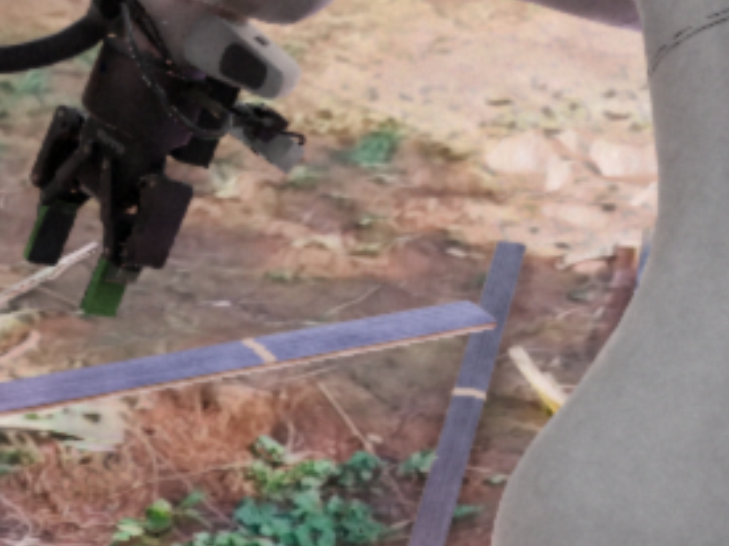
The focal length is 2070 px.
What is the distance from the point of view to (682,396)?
674mm

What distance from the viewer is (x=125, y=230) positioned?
1.347 m

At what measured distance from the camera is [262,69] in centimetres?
130.3

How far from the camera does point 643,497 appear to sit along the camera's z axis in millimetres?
658

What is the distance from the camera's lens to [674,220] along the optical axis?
2.415ft

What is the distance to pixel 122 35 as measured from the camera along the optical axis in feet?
4.283

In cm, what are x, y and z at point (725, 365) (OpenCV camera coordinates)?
(11.9, 3.1, 67.8)

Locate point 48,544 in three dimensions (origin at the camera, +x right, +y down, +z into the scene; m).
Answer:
(-0.222, 0.191, 1.475)

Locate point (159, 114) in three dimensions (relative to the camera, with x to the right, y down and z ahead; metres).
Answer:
(-0.130, -0.101, 1.318)

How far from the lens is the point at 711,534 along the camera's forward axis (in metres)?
0.654

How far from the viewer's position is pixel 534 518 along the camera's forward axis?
672 mm

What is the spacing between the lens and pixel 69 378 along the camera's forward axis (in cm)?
142.3
